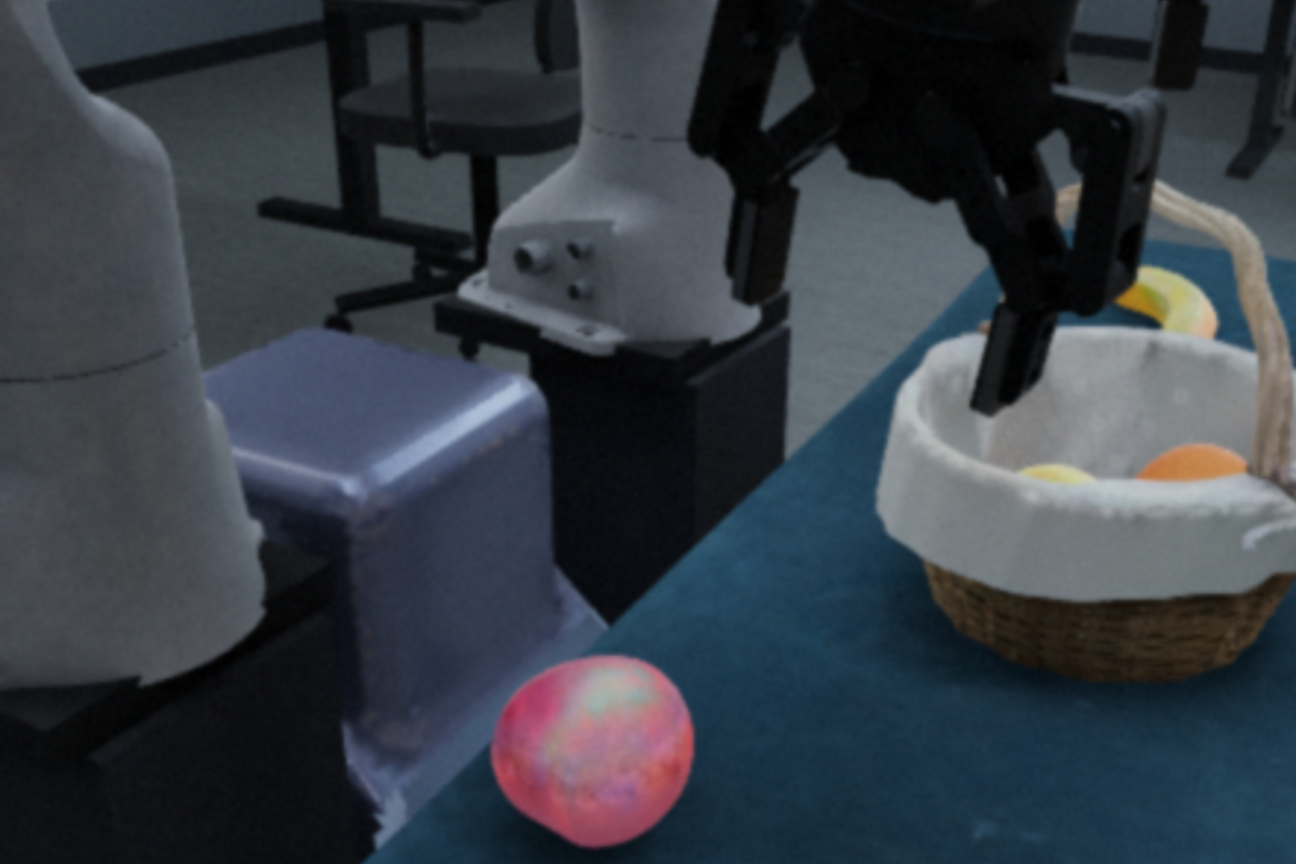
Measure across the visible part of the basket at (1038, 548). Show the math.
Real span ≈ 20.4 cm
Opposite edges: (943, 608), (1290, 349)
Span in pixels = √((1290 − 943)² + (608 − 349)²) = 433 px
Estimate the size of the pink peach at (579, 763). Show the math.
Real span ≈ 7.6 cm
Opposite edges: (527, 816), (666, 677)
Span in pixels = √((666 − 527)² + (816 − 677)²) = 197 px
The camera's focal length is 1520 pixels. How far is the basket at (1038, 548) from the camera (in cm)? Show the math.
Distance = focal length × real span / span in pixels = 1520 × 20.4 / 433 = 71.6 cm
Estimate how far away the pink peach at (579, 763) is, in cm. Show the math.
Distance = focal length × real span / span in pixels = 1520 × 7.6 / 197 = 58.6 cm
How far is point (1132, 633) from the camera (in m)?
0.70
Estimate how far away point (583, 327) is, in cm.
105.4
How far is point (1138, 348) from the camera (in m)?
0.82
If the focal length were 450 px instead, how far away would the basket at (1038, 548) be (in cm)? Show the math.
Distance = focal length × real span / span in pixels = 450 × 20.4 / 433 = 21.2 cm
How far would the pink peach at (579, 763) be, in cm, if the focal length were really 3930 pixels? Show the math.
Distance = focal length × real span / span in pixels = 3930 × 7.6 / 197 = 151.6 cm
